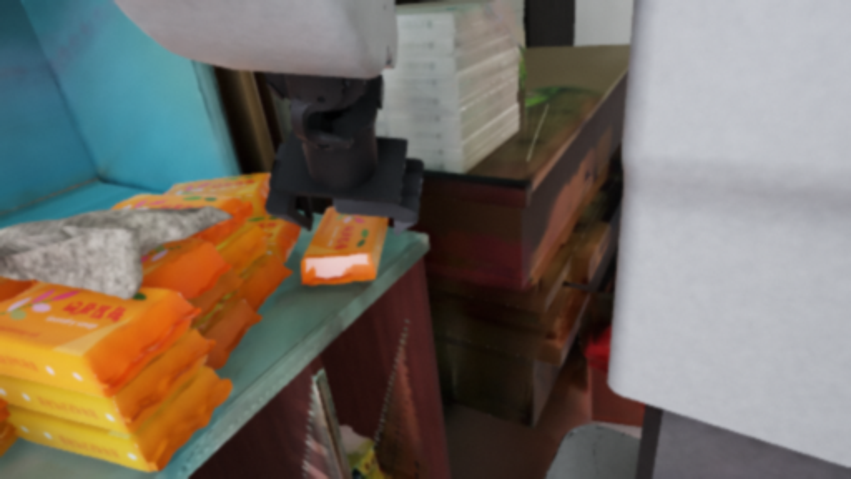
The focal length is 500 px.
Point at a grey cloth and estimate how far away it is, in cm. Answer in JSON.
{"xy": [70, 241], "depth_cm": 28.4}
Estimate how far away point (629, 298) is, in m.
0.222
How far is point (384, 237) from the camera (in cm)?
50.7
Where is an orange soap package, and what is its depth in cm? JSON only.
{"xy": [351, 238], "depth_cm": 45.8}
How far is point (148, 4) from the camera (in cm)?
17.2
